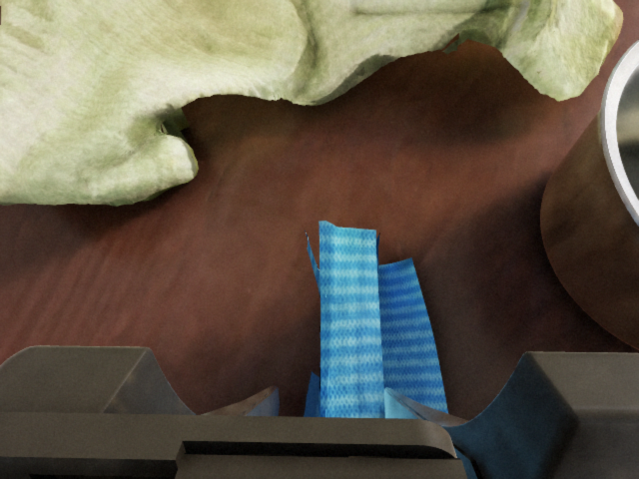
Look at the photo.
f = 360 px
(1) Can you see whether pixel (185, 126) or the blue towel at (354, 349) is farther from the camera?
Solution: Given pixel (185, 126) and the blue towel at (354, 349), the farther one from the lens is pixel (185, 126).
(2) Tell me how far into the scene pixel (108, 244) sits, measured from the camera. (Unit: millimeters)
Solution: The distance from the camera to pixel (108, 244) is 220 mm.
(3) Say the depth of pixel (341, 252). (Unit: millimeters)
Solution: Looking through the camera, pixel (341, 252) is about 144 mm away.
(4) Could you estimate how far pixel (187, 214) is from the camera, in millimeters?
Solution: Measured from the camera, pixel (187, 214) is 224 mm away.
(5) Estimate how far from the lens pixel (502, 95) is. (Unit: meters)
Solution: In this image, the depth of pixel (502, 95) is roughly 0.239 m.
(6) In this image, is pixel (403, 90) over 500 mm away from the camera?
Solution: nope
